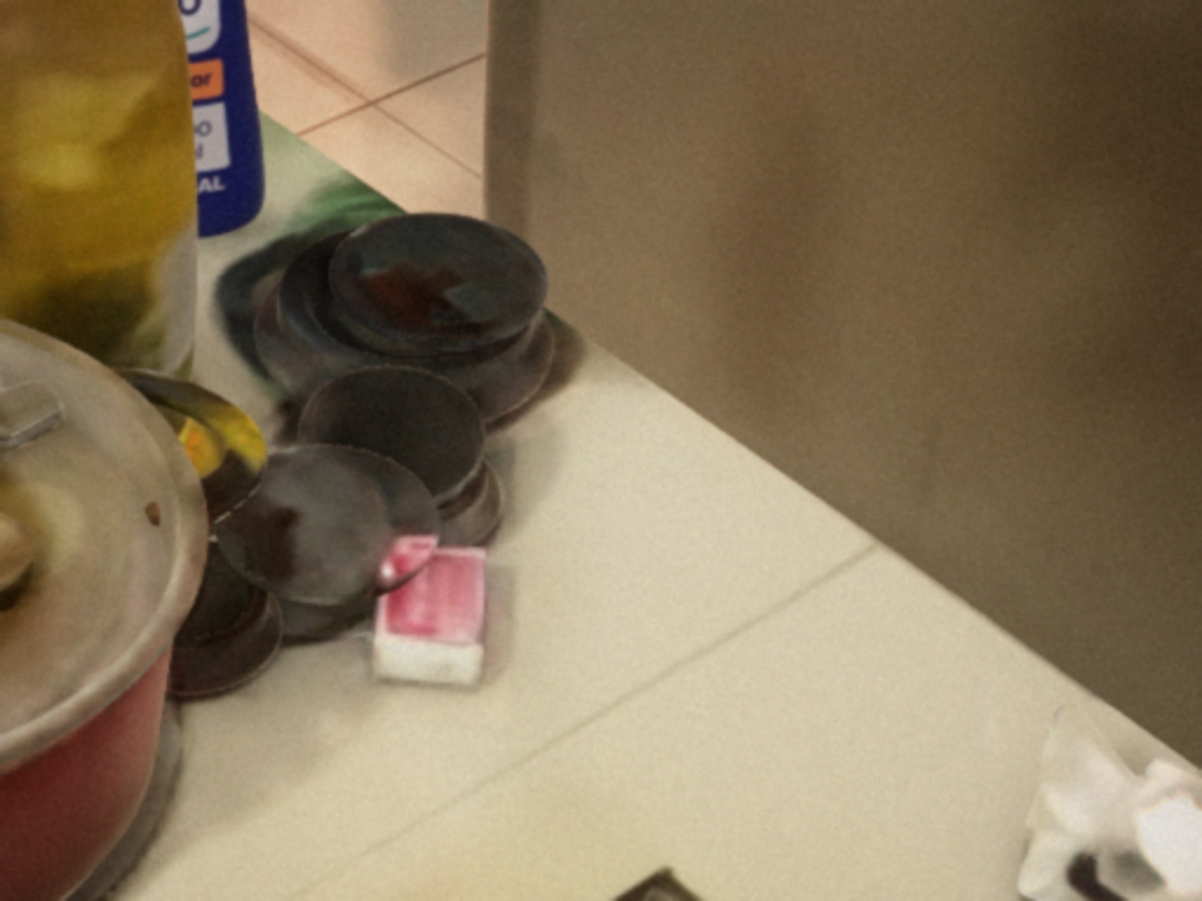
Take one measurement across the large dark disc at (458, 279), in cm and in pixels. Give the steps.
Actual size ≈ 7.9 cm
Opposite edges: (328, 279), (547, 279)
Size in pixels = 547 - 328 = 219 px
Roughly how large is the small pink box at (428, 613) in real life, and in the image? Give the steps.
Actual size ≈ 3.6 cm
Opposite edges: (373, 611), (483, 615)
Size in pixels = √((483 - 373)² + (615 - 611)²) = 110 px
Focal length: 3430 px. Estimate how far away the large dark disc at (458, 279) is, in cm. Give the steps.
Depth = focal length · actual size / size in pixels = 3430 · 7.9 / 219 = 123.7 cm
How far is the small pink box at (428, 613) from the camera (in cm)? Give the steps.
Depth = focal length · actual size / size in pixels = 3430 · 3.6 / 110 = 112.3 cm
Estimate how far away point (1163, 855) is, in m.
1.022
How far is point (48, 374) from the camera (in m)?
1.069
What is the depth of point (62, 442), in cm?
106.8
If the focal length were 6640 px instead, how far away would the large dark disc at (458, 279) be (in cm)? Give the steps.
Depth = focal length · actual size / size in pixels = 6640 · 7.9 / 219 = 239.5 cm
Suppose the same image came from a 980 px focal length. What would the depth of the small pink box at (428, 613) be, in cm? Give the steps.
Depth = focal length · actual size / size in pixels = 980 · 3.6 / 110 = 32.1 cm
